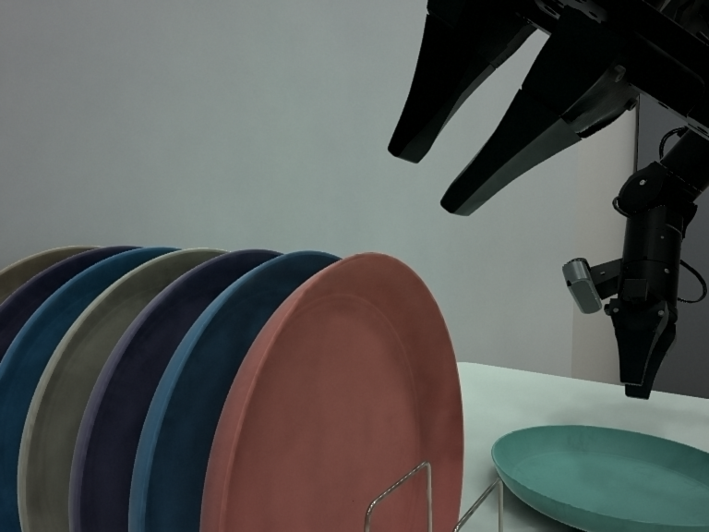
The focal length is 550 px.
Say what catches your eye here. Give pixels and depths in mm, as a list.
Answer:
- plate rack (395,486): 234 mm

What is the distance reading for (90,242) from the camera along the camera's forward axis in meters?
0.45

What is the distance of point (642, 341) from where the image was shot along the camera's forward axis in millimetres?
547

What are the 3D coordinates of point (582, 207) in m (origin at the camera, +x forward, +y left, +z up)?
(1.901, -0.784, 0.202)

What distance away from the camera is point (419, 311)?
30.7 centimetres

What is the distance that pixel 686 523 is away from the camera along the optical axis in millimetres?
404

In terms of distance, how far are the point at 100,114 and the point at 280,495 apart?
14.34 inches

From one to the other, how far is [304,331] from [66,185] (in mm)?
296

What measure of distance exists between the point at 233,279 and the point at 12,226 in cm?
21.5

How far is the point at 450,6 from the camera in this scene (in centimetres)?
20.0

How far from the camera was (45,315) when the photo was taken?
0.909 ft

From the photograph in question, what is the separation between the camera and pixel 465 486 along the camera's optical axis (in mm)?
470

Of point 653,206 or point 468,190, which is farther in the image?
point 653,206

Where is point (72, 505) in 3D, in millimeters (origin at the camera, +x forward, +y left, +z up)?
(199, 102, -87)

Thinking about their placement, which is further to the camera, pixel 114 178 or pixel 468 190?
pixel 114 178

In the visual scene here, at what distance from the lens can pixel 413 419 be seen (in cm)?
32.2

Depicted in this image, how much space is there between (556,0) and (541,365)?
146.0 centimetres

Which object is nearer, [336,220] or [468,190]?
[468,190]
